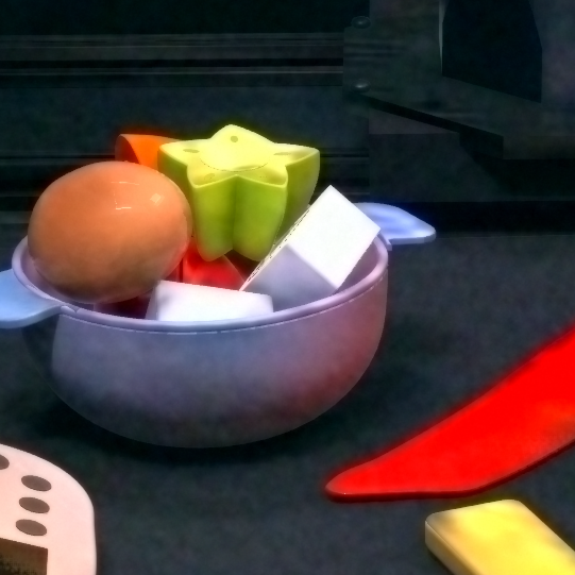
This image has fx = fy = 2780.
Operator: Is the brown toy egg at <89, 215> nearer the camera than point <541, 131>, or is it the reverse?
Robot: The brown toy egg at <89, 215>.
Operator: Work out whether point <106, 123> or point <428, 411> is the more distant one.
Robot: Point <106, 123>.
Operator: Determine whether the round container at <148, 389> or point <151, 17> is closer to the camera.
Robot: The round container at <148, 389>.
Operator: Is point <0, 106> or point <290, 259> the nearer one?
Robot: Point <290, 259>.
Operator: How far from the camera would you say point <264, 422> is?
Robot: 85.4 cm.
